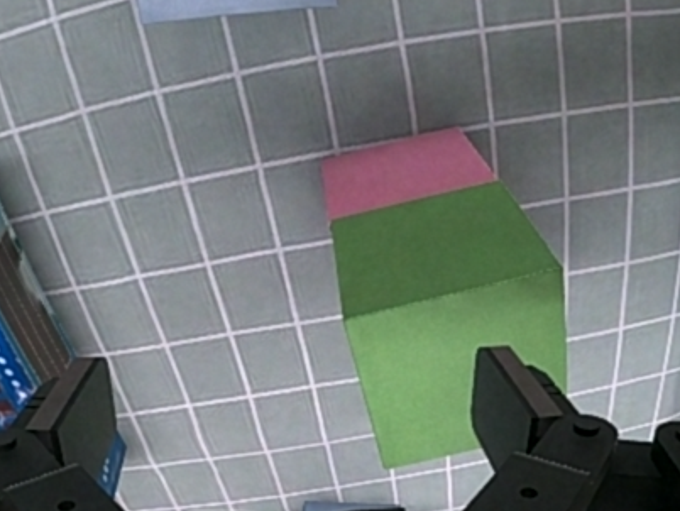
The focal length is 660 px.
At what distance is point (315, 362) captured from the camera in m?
0.384

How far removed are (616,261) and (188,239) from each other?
24.2 centimetres

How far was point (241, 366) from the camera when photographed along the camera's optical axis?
38.2 cm

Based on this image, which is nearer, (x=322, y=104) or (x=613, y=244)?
(x=322, y=104)

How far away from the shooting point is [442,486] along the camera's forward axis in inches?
17.60

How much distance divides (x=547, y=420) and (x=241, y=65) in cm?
23.3

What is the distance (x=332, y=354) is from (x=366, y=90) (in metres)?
0.156

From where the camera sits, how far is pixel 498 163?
12.98 inches

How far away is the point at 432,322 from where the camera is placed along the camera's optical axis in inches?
7.95

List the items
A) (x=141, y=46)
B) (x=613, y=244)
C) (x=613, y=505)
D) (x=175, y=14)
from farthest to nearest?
(x=613, y=244) > (x=141, y=46) > (x=175, y=14) > (x=613, y=505)

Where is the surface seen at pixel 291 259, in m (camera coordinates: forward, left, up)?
(0.348, 0.025, -0.002)

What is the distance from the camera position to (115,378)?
38.1 centimetres

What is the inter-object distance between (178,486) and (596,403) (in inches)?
11.52

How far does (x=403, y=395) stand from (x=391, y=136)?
147 millimetres

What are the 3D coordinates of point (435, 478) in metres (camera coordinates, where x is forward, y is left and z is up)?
(0.442, -0.068, -0.155)

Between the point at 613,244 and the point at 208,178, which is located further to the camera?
the point at 613,244

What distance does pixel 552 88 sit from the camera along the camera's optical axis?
31.2 cm

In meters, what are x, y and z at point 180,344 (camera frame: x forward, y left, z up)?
(0.371, 0.092, -0.051)

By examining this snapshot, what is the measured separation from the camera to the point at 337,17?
28.9 cm

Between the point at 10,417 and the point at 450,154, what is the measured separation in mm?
267

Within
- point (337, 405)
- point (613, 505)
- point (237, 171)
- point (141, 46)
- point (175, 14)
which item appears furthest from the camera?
point (337, 405)

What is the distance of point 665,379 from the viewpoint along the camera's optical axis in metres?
0.415
